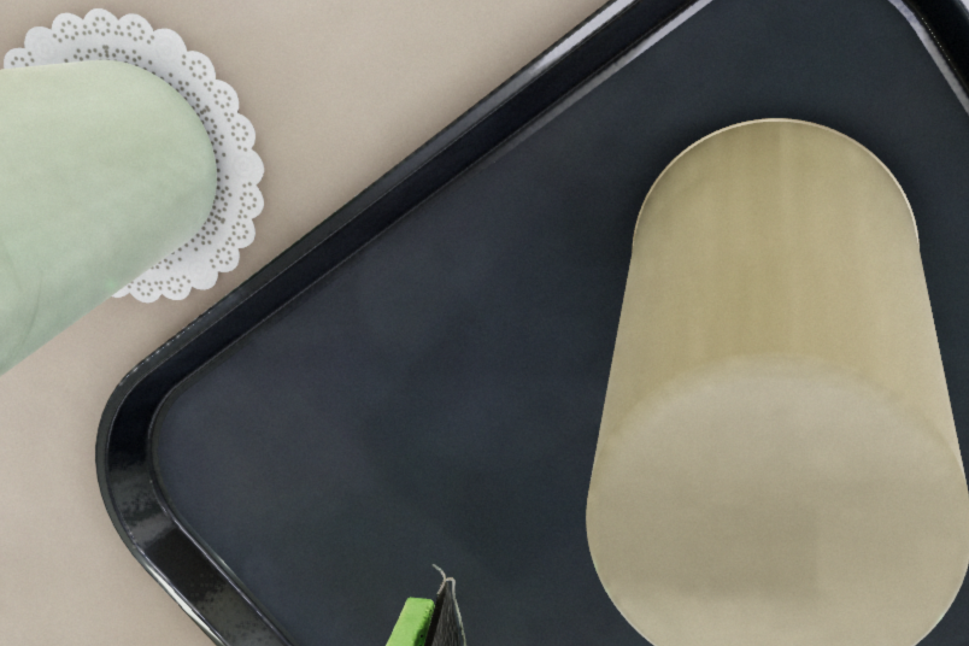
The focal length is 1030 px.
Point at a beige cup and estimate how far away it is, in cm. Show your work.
Position in the image: (806, 529)
Endpoints: (607, 385), (947, 385)
Span in pixels = 947 - 607 = 340 px
True span: about 6.3 cm
Depth = focal length * true span / span in pixels = 1030 * 6.3 / 340 = 19.1 cm
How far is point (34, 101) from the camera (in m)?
0.269
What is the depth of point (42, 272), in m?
0.249
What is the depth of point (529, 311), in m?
0.343
